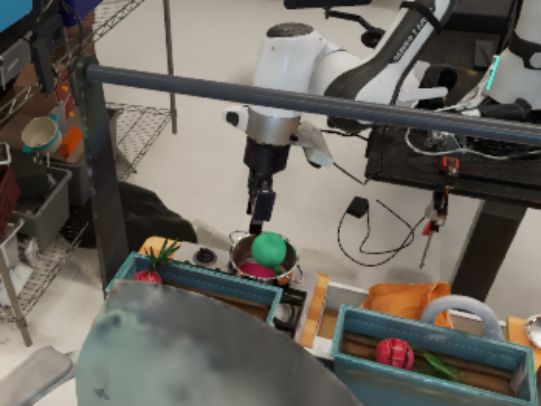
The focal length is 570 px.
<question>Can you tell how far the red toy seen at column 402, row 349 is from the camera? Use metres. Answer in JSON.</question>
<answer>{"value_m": 0.825}</answer>
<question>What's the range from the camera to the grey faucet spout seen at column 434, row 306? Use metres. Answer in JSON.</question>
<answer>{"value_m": 0.854}</answer>
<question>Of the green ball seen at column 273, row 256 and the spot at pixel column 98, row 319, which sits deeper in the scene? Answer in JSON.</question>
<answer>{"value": "green ball seen at column 273, row 256"}</answer>
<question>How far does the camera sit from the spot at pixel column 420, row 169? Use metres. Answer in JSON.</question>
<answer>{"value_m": 1.251}</answer>
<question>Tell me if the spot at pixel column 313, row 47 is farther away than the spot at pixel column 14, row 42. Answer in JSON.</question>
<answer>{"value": false}</answer>
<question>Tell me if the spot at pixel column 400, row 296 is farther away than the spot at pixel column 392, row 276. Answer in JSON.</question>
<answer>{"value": false}</answer>
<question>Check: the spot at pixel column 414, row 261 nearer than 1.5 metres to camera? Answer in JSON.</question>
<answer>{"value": false}</answer>
